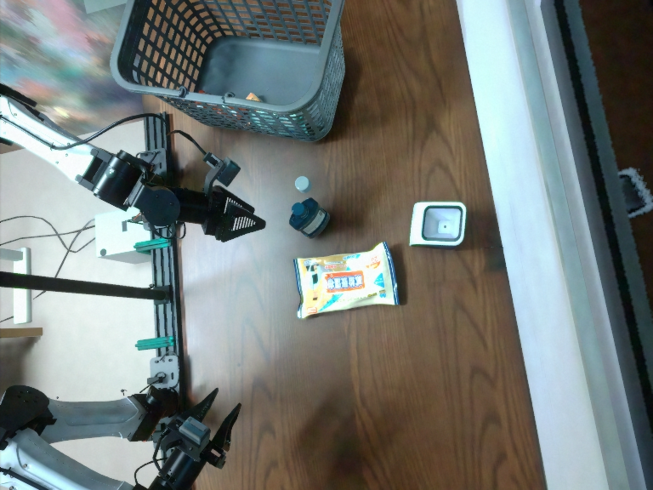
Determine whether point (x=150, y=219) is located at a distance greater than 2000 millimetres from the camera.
No.
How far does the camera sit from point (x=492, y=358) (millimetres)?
934 millimetres.
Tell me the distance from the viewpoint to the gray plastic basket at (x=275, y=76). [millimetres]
1105 millimetres.
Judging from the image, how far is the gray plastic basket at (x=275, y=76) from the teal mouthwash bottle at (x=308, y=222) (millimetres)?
406 millimetres.
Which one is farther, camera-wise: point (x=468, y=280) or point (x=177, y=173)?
Point (x=177, y=173).
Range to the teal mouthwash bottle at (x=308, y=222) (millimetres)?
932 millimetres.
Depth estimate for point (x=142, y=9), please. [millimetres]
933 millimetres.
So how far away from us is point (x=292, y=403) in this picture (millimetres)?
1006 millimetres.
